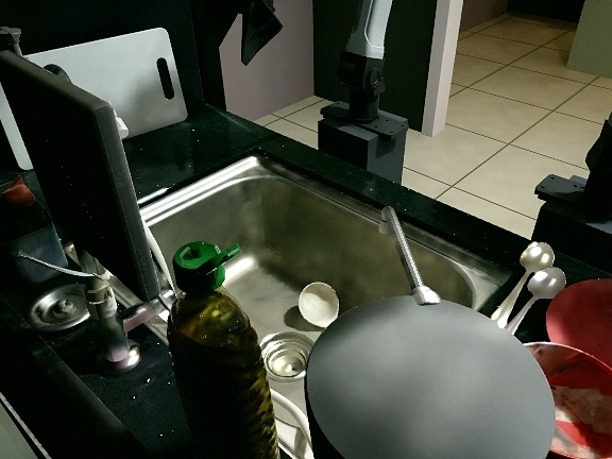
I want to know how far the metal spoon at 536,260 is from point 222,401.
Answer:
534mm
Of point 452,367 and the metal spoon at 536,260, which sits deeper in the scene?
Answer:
the metal spoon at 536,260
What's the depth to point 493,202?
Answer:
2380mm
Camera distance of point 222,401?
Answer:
366mm
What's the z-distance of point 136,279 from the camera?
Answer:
206mm
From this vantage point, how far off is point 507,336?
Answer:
298mm
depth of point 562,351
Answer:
514mm
